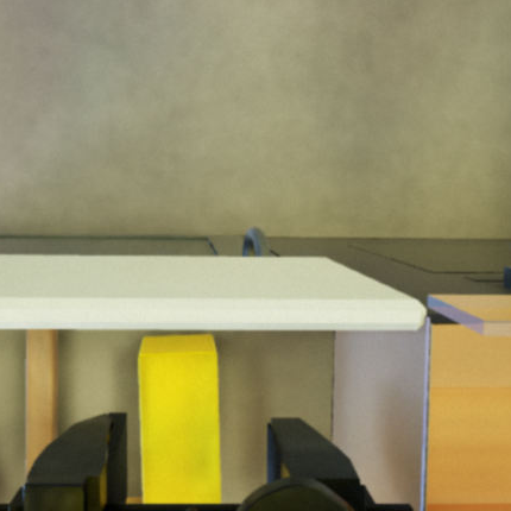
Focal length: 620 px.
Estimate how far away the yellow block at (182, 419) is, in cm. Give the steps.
Physical span ≈ 2.8 cm
Endpoints: (140, 421), (218, 418)
Apparent span = √((218 − 140)² + (421 − 418)²) = 78 px
Depth = focal length × physical span ÷ apparent span = 620 × 2.8 ÷ 78 = 22.3 cm
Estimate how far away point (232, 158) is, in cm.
69.1
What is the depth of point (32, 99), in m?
0.679
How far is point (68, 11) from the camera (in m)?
0.675
